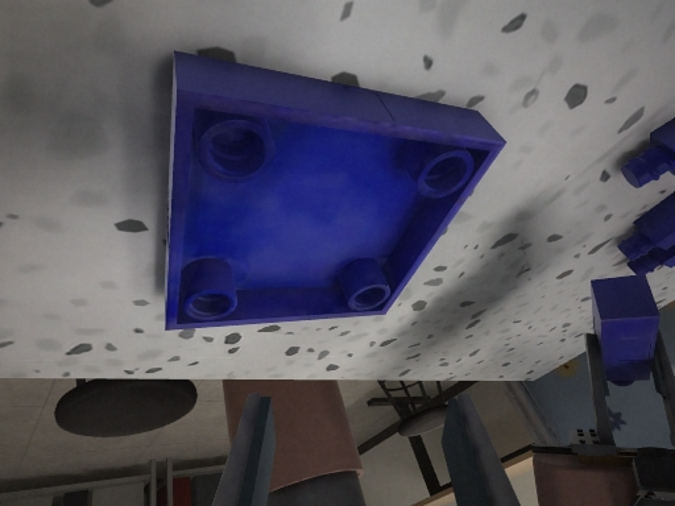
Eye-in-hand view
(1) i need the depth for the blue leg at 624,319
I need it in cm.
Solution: 24.5
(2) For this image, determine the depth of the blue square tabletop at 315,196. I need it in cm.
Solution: 23.9
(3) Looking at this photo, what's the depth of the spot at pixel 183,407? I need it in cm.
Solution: 109.6
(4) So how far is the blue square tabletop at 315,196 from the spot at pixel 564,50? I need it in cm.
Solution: 15.7
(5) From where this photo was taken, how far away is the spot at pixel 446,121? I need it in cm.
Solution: 20.5
